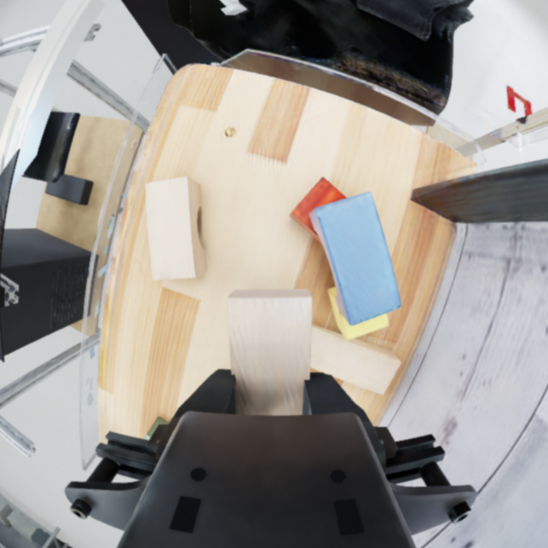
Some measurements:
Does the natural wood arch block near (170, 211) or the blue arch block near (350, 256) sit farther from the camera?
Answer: Of the natural wood arch block near (170, 211) and the blue arch block near (350, 256), the more remote from the camera is the natural wood arch block.
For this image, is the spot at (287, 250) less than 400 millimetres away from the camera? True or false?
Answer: true
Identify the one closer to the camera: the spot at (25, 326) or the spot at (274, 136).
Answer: For the spot at (25, 326) versus the spot at (274, 136), closer to the camera is the spot at (274, 136).
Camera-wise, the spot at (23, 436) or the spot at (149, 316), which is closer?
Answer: Of the spot at (23, 436) and the spot at (149, 316), the one in front from the camera's view is the spot at (149, 316).
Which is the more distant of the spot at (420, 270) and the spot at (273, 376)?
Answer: Of the two, the spot at (420, 270) and the spot at (273, 376), the farther is the spot at (420, 270).
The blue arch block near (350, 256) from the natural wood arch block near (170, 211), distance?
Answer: In the real scene, the blue arch block near (350, 256) and the natural wood arch block near (170, 211) are separated by 106 millimetres, point to point.
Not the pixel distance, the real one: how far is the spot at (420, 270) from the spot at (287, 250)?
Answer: The distance of the spot at (420, 270) from the spot at (287, 250) is about 101 millimetres.
